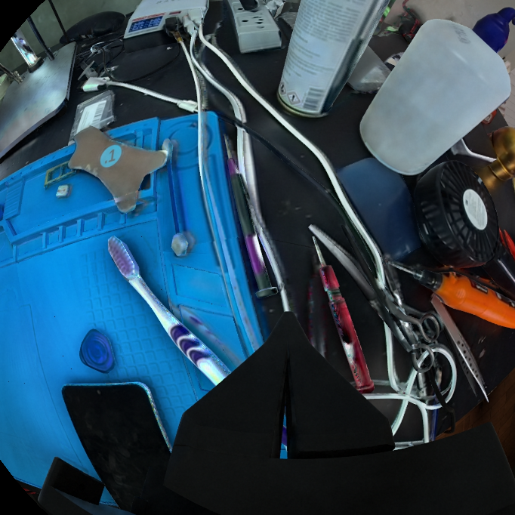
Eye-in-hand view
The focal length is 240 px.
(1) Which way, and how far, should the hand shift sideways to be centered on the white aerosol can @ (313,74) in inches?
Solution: Best guess: 0.6 inches right.
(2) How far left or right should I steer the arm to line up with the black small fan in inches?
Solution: Around 4.9 inches right.
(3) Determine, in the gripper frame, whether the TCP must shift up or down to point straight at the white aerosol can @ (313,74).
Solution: You'd move up.
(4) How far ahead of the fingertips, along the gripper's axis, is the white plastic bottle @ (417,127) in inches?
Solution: 3.0 inches along the approach axis.
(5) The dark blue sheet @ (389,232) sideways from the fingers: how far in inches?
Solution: Approximately 3.0 inches right.
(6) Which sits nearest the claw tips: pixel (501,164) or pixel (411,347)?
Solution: That would be pixel (411,347).
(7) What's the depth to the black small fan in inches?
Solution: The depth is 6.0 inches.
